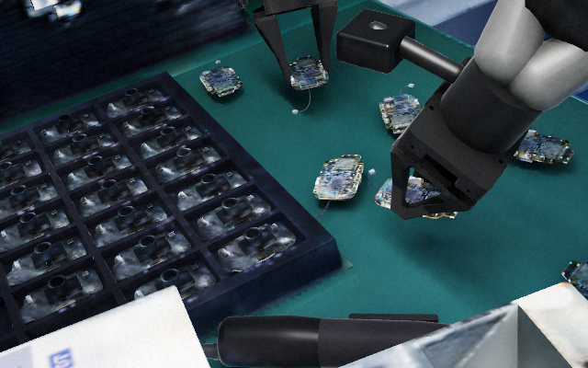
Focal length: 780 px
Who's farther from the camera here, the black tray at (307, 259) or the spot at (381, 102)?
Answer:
the spot at (381, 102)
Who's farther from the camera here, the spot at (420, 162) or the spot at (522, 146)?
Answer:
the spot at (522, 146)
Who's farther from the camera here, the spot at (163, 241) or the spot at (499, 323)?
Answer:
the spot at (163, 241)
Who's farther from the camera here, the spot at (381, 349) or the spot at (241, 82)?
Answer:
the spot at (241, 82)
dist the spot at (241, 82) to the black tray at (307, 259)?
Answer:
33.0 cm
